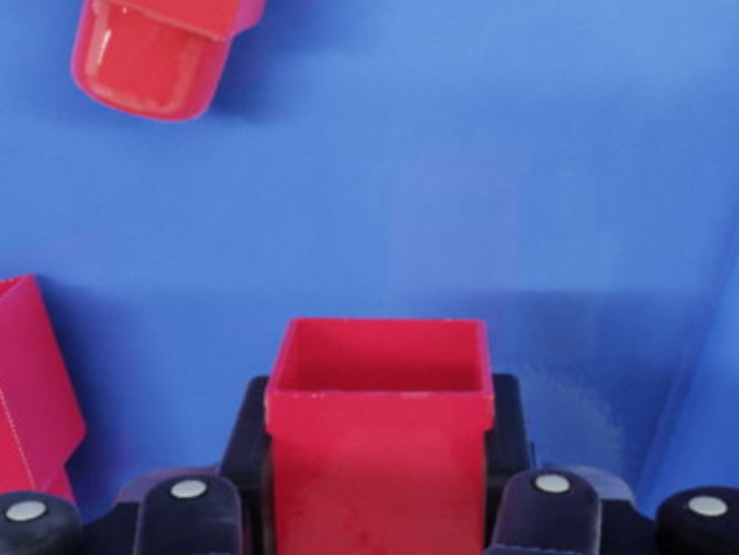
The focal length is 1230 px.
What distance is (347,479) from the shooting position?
173 millimetres

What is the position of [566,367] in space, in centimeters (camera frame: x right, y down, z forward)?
(4.2, 1.9, 26.0)

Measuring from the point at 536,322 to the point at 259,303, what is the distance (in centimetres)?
5.9

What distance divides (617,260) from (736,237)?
0.081 ft

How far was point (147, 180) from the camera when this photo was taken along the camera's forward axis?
0.839 feet

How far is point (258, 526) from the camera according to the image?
0.529 ft

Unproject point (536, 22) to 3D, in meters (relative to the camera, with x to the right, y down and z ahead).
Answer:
(0.033, -0.050, 0.239)

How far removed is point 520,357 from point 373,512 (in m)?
0.09

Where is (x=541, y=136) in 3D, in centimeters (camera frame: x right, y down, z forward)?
(3.5, -2.9, 24.6)

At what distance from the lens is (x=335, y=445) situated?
0.563ft

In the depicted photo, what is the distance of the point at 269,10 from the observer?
0.24 m

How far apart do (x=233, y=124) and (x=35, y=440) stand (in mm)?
73

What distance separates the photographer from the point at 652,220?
0.816 feet

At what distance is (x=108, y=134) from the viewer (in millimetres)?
254

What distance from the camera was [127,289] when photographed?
26.3 cm

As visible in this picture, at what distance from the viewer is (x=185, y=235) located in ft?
0.85
